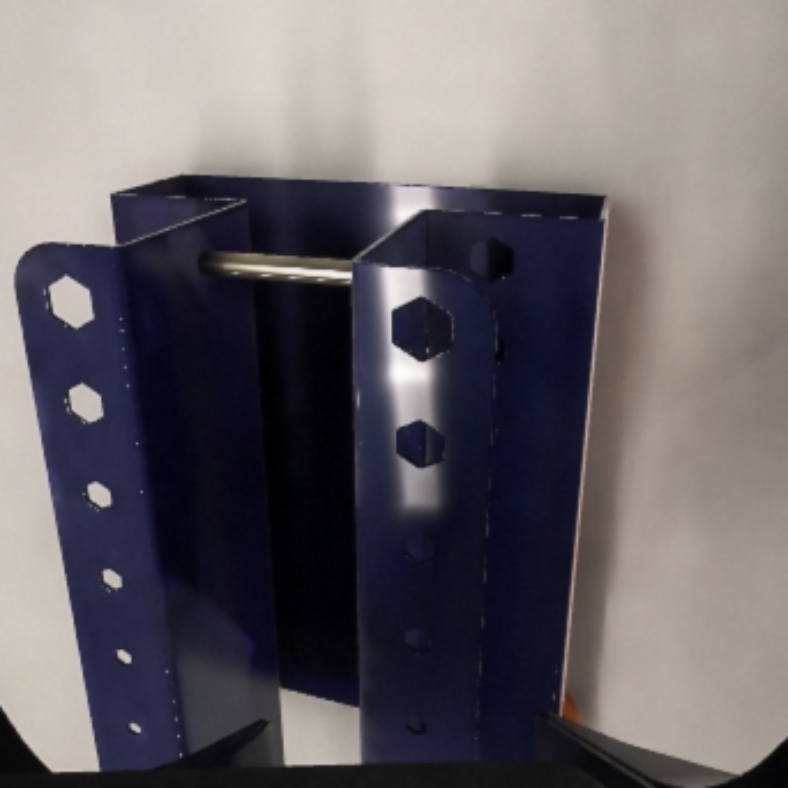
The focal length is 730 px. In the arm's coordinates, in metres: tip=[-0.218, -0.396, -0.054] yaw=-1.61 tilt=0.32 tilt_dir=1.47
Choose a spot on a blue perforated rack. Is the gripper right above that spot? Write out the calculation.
Blue perforated rack: pixel (319, 355)
Going straight down, the gripper lands at: (410, 717)
Error right in the image ≈ -0.051 m
Error up in the image ≈ 0.041 m
Image right, in the arm's axes = (cos(yaw), sin(yaw)) = (cos(-1.61), sin(-1.61)) = (-0.039, -0.999)
Image up, in the arm's axes = (-sin(yaw), cos(yaw)) = (0.999, -0.039)
Move = error right × image right + error up × image up = -0.051 × (-0.039, -0.999) + 0.041 × (0.999, -0.039) = (0.043, 0.049) m
Goal = tip + move = (-0.218, -0.396) + (0.043, 0.049) = (-0.175, -0.347) m
Distance to move = √(0.043² + 0.049²) = 0.065 m
Lined up (within 0.02 m)? 0.065 ≥ 0.02, so no
